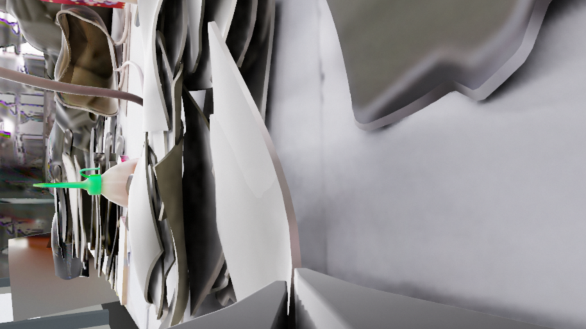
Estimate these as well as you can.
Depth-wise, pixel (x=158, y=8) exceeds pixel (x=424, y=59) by 11.9 centimetres.
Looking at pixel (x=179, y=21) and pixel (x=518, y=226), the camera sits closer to pixel (x=518, y=226).
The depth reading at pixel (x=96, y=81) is 111.2 centimetres.
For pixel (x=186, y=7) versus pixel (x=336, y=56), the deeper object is pixel (x=186, y=7).
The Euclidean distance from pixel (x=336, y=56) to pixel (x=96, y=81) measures 107.7 centimetres.
